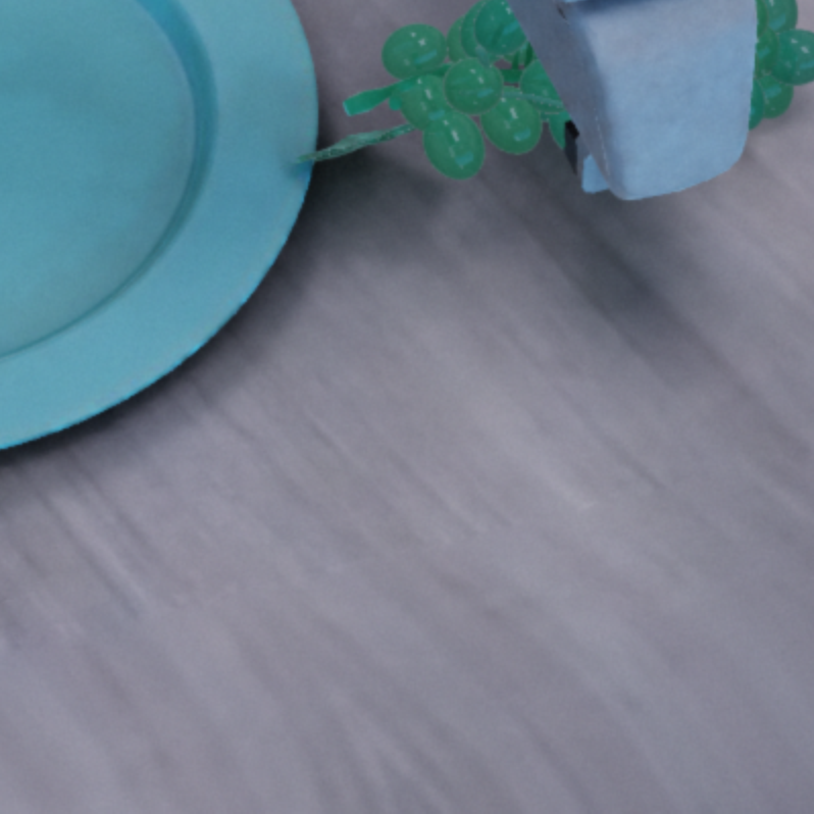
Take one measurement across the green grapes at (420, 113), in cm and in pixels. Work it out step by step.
True span ≈ 4.4 cm
Endpoints: (394, 30), (440, 173)
Span in pixels = √((440 - 394)² + (173 - 30)²) = 150 px
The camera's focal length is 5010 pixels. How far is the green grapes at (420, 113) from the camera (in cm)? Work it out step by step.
Depth = focal length × true span / span in pixels = 5010 × 4.4 / 150 = 147.0 cm
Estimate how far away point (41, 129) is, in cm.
151.3
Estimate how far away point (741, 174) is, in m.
1.491
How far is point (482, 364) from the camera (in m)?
1.455
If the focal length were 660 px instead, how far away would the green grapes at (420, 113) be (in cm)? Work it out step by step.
Depth = focal length × true span / span in pixels = 660 × 4.4 / 150 = 19.4 cm
